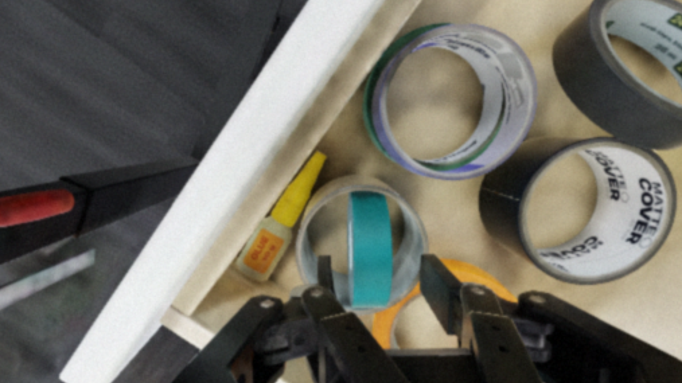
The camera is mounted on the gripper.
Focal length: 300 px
is the surface at (256, 96) nearer to camera compared to the black tape roll near (627, 204)
Answer: yes
How much is the distance from the glue tube near (256, 262) to the black tape roll near (627, 204) (cm)?
Answer: 24.8
Camera-to-grey tape roll near (608, 105) range (cm)?
Answer: 16.6
What's the depth of the teal tape roll near (377, 235) in this frame (cm)?
Answer: 16.0
Which of the glue tube near (256, 262) and the surface at (394, 143) is at the front, depth-wise?
Answer: surface at (394, 143)
